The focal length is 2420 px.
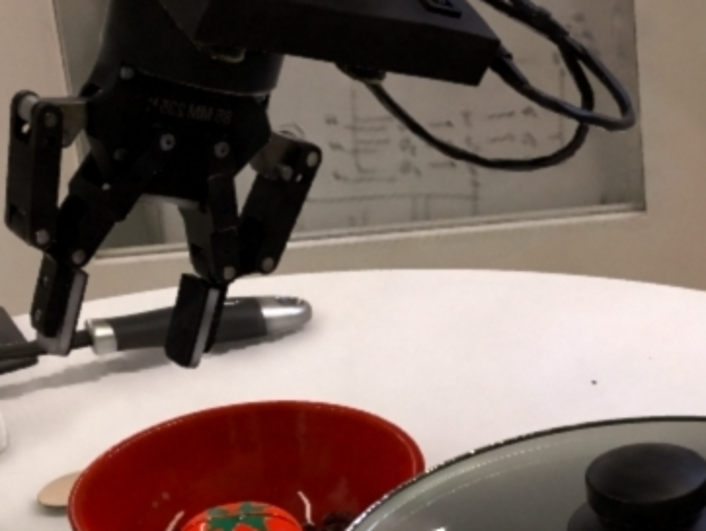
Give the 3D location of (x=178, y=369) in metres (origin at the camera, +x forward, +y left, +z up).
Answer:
(1.340, 0.097, -0.058)

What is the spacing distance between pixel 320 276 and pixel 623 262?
3.732ft

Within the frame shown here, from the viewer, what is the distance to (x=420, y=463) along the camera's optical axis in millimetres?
1090

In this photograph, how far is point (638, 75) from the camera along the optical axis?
2.460m

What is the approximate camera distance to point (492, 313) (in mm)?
1364

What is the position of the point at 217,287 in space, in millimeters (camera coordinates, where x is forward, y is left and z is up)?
(1013, 57, -9)

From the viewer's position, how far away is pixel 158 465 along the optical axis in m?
1.150

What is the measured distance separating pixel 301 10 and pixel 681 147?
1.639m

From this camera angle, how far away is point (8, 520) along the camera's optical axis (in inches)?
47.25

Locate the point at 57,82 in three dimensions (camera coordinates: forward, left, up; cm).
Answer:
(247.0, 30.2, 18.6)

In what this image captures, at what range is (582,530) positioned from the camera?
86.2cm

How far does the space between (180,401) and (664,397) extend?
0.851ft

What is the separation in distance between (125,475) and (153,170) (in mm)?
219

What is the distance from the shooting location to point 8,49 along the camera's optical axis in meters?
2.457

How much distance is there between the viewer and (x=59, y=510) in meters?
1.204

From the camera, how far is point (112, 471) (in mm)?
1129
